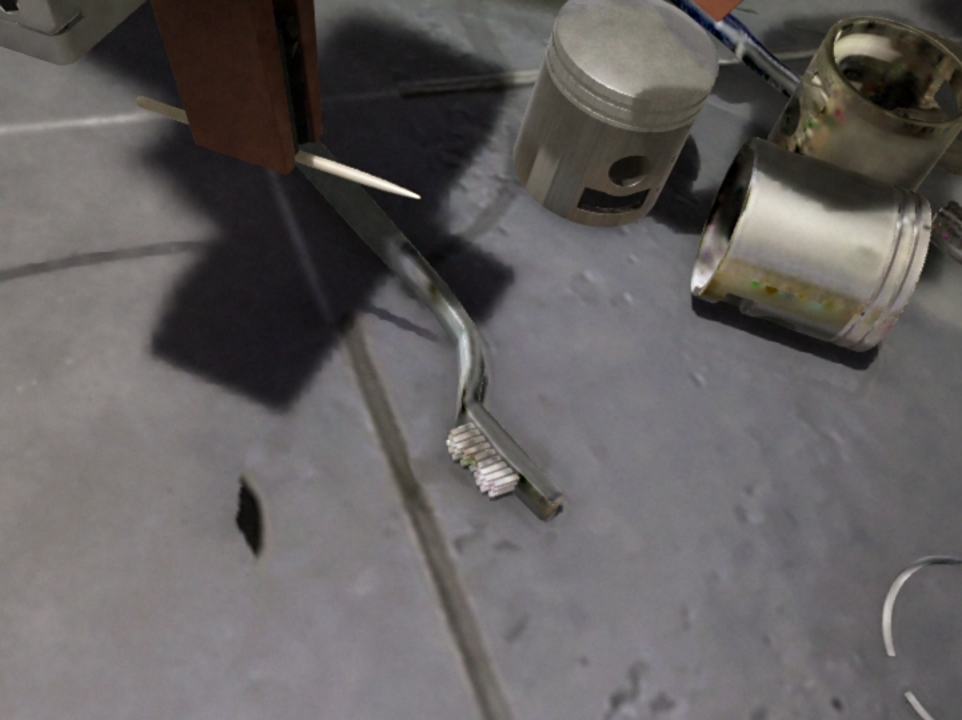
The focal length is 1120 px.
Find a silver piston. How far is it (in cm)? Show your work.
Pixel: (835, 247)
Opposite edges: (785, 327), (840, 166)
Size in the image = sqrt((840 - 785)^2 + (327 - 166)^2) = 170 px
Real size: about 5.7 cm
Distance = focal length * real size / size in the image = 1120 * 5.7 / 170 = 37.6 cm
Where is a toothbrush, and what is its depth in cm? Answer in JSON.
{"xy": [958, 230], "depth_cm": 43.0}
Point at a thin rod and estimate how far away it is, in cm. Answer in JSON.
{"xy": [330, 164], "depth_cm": 27.7}
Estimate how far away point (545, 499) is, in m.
0.323
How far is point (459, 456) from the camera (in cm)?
33.3
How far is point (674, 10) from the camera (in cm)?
38.7
